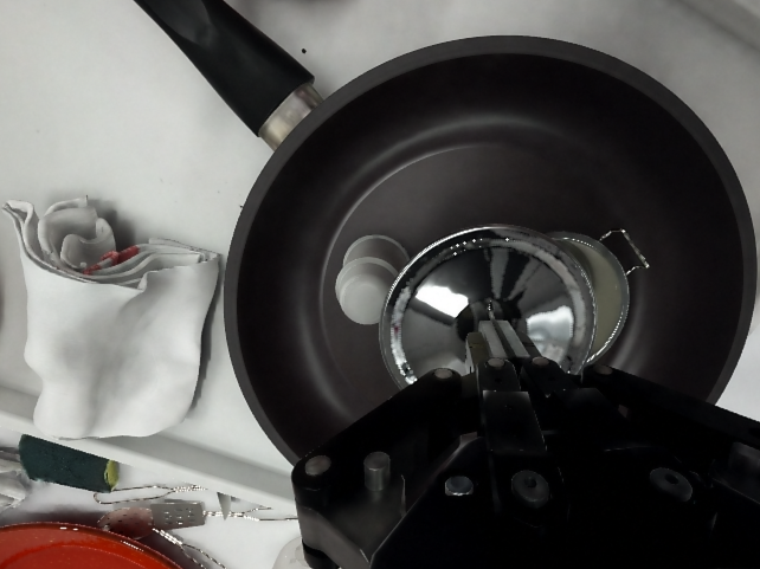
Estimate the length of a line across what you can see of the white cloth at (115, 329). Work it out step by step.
Physical size ≈ 14.8 cm
Opposite edges: (109, 224), (123, 435)
Size in pixels = √((123 − 109)² + (435 − 224)²) = 211 px
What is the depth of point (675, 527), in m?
0.064
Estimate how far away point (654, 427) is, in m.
0.106
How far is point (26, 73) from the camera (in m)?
0.224
